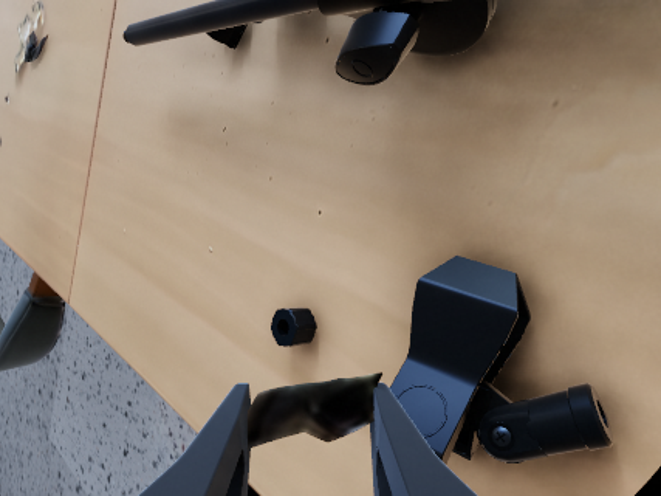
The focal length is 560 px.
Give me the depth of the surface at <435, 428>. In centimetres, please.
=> 20.3
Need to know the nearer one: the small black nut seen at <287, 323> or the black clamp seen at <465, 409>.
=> black clamp
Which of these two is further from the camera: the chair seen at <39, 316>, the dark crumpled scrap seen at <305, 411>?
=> chair
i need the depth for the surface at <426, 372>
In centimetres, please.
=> 21.8
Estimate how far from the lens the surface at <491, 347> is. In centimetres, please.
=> 20.8
